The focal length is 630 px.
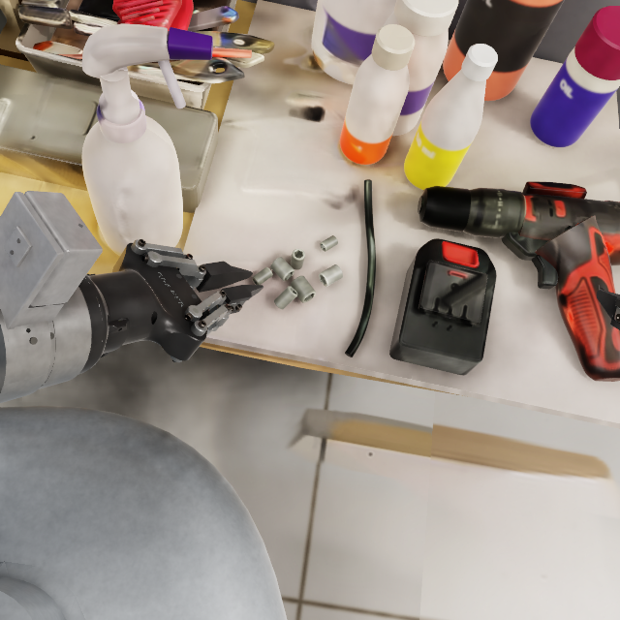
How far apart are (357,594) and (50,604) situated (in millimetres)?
397

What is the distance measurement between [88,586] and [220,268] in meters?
0.26

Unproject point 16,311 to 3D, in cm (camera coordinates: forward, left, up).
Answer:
(31.5, 14.6, -0.1)

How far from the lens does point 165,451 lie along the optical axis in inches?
21.67

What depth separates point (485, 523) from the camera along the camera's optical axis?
2.611ft

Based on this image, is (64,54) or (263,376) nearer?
(64,54)

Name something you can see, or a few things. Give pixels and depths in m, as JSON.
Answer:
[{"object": "white plastic bottle", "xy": [140, 180], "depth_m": 0.459}, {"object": "black drill battery", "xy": [449, 286], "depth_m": 0.534}]

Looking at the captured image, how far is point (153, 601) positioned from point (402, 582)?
0.37 m

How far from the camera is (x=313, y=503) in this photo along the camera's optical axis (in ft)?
2.56

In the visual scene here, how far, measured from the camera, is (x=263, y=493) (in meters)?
0.78

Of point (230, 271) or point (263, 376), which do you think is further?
point (263, 376)

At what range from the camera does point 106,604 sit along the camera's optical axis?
1.568 feet

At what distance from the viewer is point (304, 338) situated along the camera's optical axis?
0.54 m

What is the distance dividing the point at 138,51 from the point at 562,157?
460 millimetres

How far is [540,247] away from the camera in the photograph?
572 mm

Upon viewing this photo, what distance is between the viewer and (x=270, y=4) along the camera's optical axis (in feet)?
2.30

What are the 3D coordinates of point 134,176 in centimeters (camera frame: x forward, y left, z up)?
(45.5, 12.6, 9.6)

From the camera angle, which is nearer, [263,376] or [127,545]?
[127,545]
